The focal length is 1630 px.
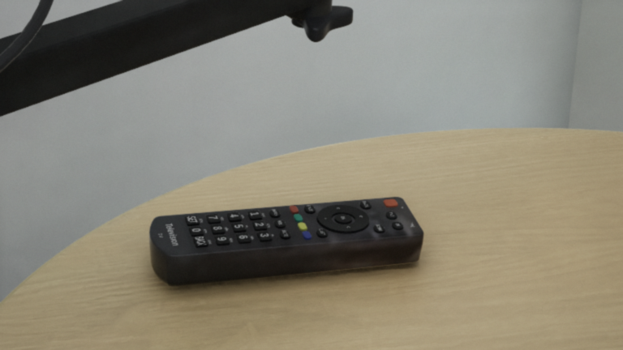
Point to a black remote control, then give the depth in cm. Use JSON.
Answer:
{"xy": [276, 236], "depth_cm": 94.0}

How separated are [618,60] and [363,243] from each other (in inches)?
24.27

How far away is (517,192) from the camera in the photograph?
1.054m

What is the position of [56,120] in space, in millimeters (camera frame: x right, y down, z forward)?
(-209, -45, 1332)

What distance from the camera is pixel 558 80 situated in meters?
1.554

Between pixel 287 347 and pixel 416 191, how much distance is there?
20.1cm

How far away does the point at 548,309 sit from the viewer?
3.053ft

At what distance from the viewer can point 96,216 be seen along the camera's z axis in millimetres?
1391

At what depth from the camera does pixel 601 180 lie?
3.526 feet

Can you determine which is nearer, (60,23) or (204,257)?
(60,23)

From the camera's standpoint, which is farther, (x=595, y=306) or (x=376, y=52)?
(x=376, y=52)

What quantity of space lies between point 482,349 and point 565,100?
0.714 meters

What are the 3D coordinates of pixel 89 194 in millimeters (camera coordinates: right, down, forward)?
(-188, 16, 1378)

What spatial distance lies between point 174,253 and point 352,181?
17.9cm

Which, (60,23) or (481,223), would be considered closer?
(60,23)

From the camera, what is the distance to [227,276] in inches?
36.69

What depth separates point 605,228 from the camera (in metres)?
1.018

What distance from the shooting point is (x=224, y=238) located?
0.931 metres
